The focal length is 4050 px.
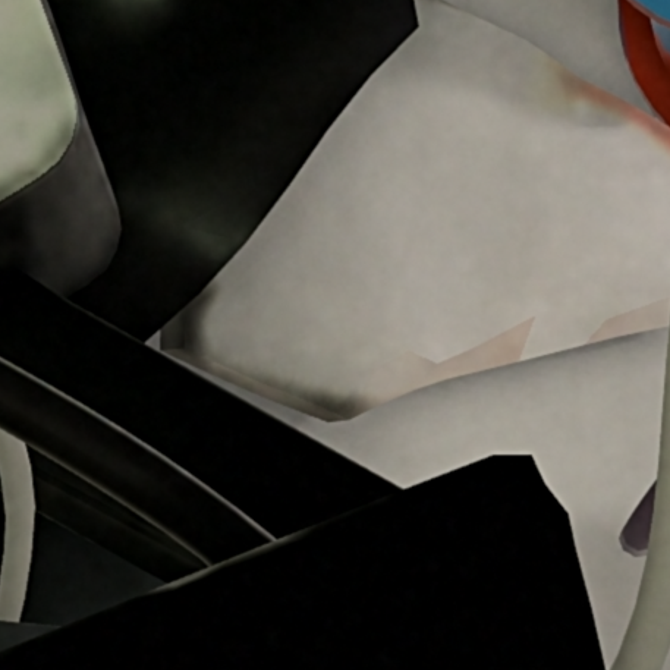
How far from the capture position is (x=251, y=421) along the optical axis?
1.602 ft

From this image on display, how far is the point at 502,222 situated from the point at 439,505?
9.10 inches

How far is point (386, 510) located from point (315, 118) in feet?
0.688

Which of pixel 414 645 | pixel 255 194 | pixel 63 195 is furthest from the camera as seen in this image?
pixel 255 194

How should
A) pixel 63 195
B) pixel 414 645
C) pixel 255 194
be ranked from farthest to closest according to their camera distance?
pixel 255 194, pixel 63 195, pixel 414 645

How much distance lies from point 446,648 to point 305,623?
11 millimetres

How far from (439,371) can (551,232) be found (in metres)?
0.024

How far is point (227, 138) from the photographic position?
1.666 ft

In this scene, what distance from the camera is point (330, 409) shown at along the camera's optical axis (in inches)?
20.94

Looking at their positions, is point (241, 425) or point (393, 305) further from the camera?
point (393, 305)

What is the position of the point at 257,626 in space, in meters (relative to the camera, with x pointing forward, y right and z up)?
(0.300, -0.006, -0.022)

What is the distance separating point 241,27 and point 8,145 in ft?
0.190

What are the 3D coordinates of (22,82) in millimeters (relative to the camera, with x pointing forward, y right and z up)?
(464, -36, 29)

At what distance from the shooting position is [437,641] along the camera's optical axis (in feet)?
0.975

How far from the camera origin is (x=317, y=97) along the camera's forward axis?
509 millimetres

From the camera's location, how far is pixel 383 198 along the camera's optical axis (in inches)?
21.03

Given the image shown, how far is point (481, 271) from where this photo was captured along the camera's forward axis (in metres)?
0.532

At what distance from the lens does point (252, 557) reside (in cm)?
30.5

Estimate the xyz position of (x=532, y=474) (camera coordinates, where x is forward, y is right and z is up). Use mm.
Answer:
(305, 15, -10)

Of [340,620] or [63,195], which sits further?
[63,195]

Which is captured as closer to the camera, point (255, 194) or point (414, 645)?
point (414, 645)

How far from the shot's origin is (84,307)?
1.659 feet
